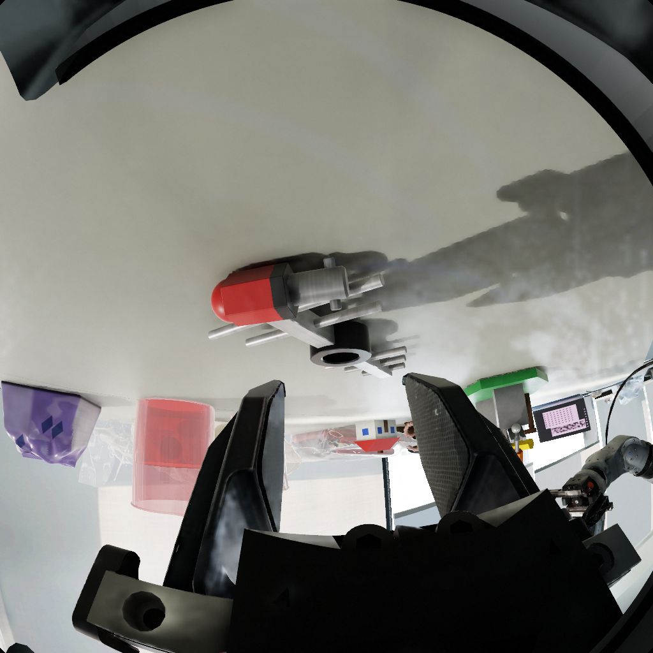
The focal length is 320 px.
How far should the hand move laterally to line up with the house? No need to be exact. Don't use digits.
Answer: nine centimetres to the right
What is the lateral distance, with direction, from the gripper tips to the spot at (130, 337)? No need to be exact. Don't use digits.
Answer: ten centimetres to the left
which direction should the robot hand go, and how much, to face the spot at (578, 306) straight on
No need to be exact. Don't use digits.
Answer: twelve centimetres to the right / two centimetres up
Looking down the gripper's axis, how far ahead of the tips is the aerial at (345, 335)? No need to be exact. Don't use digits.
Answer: two centimetres
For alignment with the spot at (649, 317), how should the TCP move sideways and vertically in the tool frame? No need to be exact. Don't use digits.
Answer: twenty-four centimetres to the right / one centimetre up
